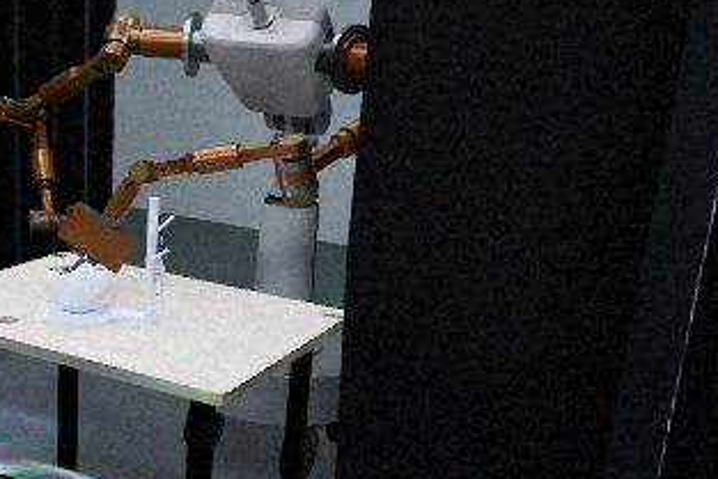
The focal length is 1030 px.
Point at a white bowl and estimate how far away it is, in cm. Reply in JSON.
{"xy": [88, 280], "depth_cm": 205.9}
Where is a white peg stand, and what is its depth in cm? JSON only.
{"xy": [102, 315], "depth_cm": 209.9}
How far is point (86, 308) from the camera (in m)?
2.08
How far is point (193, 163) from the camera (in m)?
2.21
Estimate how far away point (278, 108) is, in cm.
265.3
